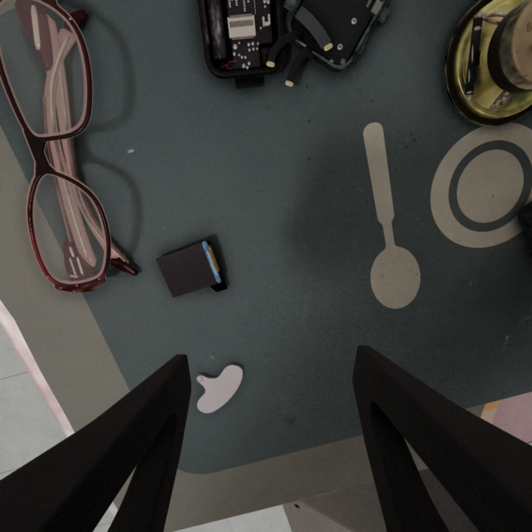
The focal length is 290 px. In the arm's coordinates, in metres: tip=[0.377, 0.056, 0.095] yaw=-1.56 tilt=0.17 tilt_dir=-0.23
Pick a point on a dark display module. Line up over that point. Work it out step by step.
Dark display module: at (193, 264)
Going straight down, the gripper lands at: (262, 273)
Gap right in the image ≈ -0.039 m
Gap up in the image ≈ 0.007 m
Image right, in the arm's axes = (cos(yaw), sin(yaw)) = (cos(-1.56), sin(-1.56)) = (0.011, -1.000)
Image up, in the arm's axes = (-sin(yaw), cos(yaw)) = (1.000, 0.011)
Move = gap right × image right + gap up × image up = -0.039 × (0.011, -1.000) + 0.007 × (1.000, 0.011) = (0.007, 0.039) m
Goal = tip + move = (0.377, 0.056) + (0.007, 0.039) = (0.384, 0.095) m
Length of the move = √(0.007² + 0.039²) = 0.040 m
Lined up already (within 0.02 m)? 0.040 ≥ 0.02, so no
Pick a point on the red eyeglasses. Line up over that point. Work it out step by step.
Red eyeglasses: at (32, 46)
Going straight down, the gripper lands at: (262, 273)
Gap right in the image ≈ -0.098 m
Gap up in the image ≈ 0.107 m
Image right, in the arm's axes = (cos(yaw), sin(yaw)) = (cos(-1.56), sin(-1.56)) = (0.011, -1.000)
Image up, in the arm's axes = (-sin(yaw), cos(yaw)) = (1.000, 0.011)
Move = gap right × image right + gap up × image up = -0.098 × (0.011, -1.000) + 0.107 × (1.000, 0.011) = (0.106, 0.099) m
Goal = tip + move = (0.377, 0.056) + (0.106, 0.099) = (0.483, 0.155) m
Length of the move = √(0.106² + 0.099²) = 0.145 m
Lined up already (within 0.02 m)? 0.145 ≥ 0.02, so no
